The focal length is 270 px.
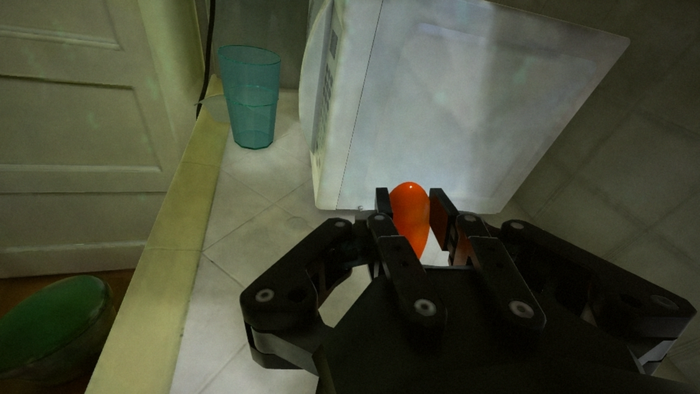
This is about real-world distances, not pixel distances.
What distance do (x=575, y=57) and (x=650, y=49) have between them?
0.474ft

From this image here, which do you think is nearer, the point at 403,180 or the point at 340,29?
the point at 340,29

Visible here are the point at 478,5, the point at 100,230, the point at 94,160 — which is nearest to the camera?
the point at 478,5

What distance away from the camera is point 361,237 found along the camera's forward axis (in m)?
0.121

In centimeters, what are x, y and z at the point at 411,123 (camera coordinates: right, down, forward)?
(6.4, -7.7, 28.4)

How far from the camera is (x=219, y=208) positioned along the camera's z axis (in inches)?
13.63

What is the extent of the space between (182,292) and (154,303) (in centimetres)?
2.2

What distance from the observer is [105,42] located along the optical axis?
0.652m

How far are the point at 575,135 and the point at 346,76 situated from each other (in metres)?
0.369

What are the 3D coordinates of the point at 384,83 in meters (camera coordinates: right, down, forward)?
(0.032, -0.106, 0.252)

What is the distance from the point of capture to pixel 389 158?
0.309 meters

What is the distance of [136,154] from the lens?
0.855m

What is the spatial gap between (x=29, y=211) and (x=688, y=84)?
61.71 inches

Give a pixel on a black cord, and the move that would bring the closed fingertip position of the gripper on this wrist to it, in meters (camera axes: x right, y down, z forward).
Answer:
(211,2), offset (-0.270, -0.334, 0.286)

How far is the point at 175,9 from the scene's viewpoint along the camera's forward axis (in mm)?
531

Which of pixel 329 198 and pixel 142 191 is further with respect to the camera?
pixel 142 191

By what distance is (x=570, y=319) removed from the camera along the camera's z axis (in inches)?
3.06

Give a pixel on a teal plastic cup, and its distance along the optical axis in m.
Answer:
(250,94), 0.386 m

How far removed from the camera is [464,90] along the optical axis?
270mm

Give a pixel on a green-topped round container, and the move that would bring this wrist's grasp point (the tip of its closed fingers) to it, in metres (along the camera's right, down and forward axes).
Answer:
(89, 340), offset (-0.851, 0.447, 0.673)
